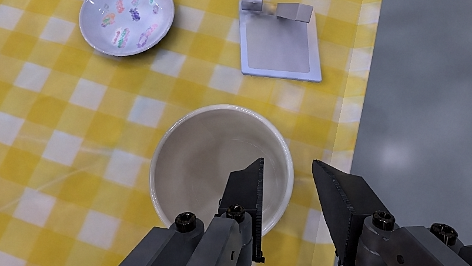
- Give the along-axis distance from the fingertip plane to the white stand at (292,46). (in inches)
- 5.1 in
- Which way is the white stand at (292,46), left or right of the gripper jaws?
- Right
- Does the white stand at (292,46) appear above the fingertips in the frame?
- Yes
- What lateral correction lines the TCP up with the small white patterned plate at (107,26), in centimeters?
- Left by 17.6 cm
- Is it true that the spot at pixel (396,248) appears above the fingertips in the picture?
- No
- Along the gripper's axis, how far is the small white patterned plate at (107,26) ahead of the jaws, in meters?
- 0.134 m
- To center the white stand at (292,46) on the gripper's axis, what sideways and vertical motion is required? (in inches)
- Right by 0.5 in and up by 2.8 in
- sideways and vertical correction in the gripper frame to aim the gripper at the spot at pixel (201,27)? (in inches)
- Left by 3.2 in and up by 3.5 in
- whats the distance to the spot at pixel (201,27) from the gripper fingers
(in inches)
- 7.3 in
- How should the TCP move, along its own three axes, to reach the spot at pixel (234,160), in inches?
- Left by 1.6 in, down by 1.1 in and forward by 2.8 in
